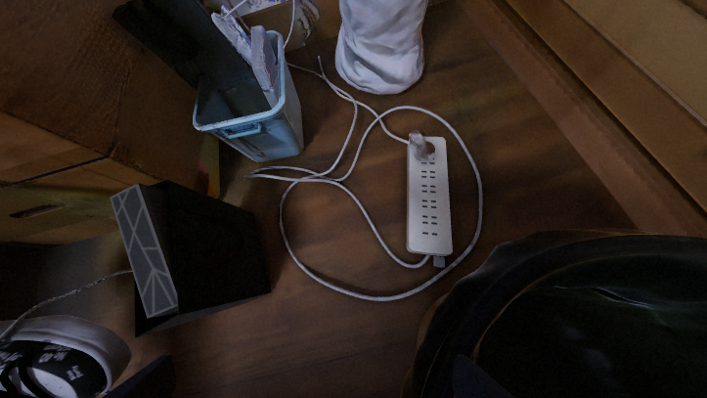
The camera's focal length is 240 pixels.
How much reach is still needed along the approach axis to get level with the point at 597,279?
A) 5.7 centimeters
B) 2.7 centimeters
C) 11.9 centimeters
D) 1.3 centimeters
A
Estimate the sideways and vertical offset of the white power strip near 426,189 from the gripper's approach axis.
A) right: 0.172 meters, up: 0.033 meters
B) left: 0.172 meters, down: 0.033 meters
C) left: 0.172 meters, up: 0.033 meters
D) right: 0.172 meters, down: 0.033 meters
D
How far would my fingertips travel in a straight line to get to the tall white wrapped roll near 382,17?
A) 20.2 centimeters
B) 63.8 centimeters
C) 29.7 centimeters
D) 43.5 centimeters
D
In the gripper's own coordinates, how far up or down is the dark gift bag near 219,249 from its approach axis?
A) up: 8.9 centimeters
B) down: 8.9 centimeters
B
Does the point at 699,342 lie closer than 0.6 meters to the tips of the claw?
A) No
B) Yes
B
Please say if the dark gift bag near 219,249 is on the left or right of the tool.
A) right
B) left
B
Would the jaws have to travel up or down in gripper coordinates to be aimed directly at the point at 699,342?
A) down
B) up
A
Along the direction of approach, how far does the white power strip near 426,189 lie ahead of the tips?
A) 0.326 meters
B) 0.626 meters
A
